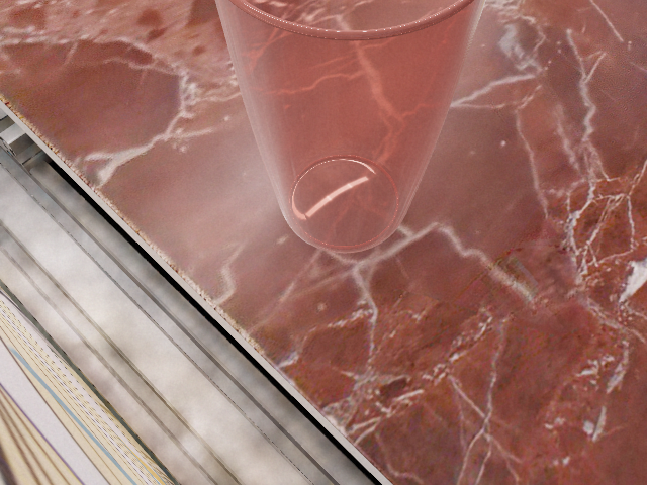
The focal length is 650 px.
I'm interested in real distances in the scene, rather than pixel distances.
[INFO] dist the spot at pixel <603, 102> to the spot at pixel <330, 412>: 21 cm.
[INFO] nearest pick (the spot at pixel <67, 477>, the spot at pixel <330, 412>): The spot at pixel <67, 477>.
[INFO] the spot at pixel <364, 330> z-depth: 27 cm.
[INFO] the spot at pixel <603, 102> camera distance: 33 cm.
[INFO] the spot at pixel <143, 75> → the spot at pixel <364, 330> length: 18 cm.
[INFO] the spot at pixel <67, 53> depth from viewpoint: 35 cm.
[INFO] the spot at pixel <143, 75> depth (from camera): 34 cm.
